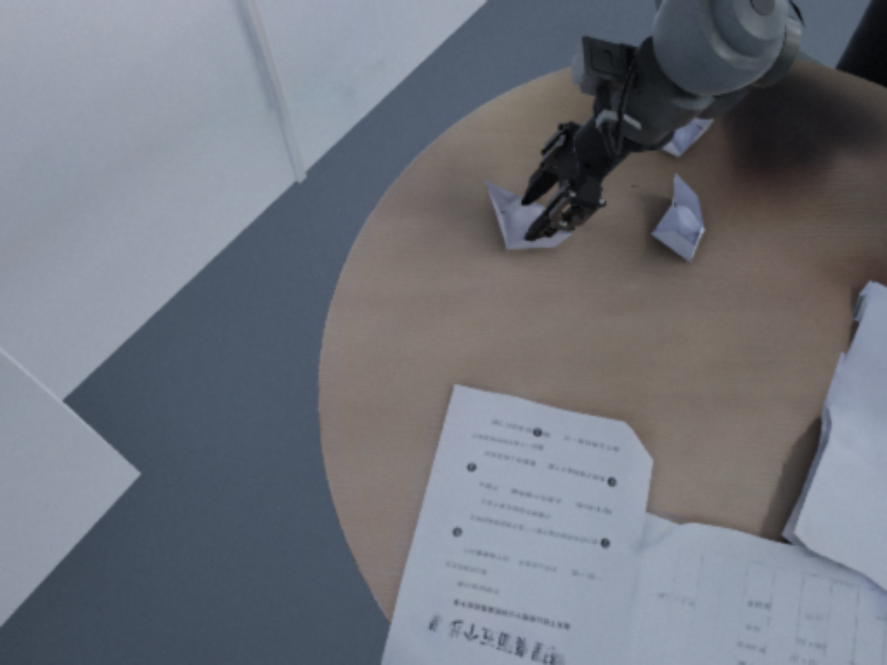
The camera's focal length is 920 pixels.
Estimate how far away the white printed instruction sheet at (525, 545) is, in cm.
84.5
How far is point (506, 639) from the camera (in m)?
0.816
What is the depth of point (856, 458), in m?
0.858
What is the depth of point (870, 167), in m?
1.020
